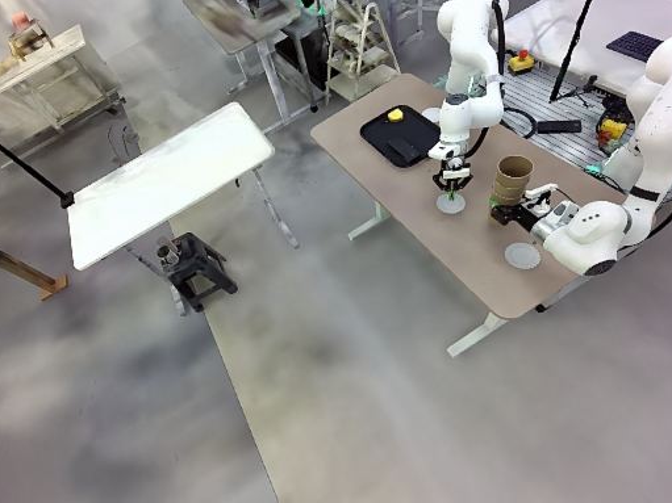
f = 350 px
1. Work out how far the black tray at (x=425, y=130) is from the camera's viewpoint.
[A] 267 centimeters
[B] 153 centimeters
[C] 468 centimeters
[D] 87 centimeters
[B]
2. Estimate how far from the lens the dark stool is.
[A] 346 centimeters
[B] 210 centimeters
[B]
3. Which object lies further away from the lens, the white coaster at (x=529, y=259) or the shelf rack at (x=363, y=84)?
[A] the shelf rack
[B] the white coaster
[A]
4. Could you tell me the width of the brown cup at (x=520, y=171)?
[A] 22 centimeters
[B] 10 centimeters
[B]
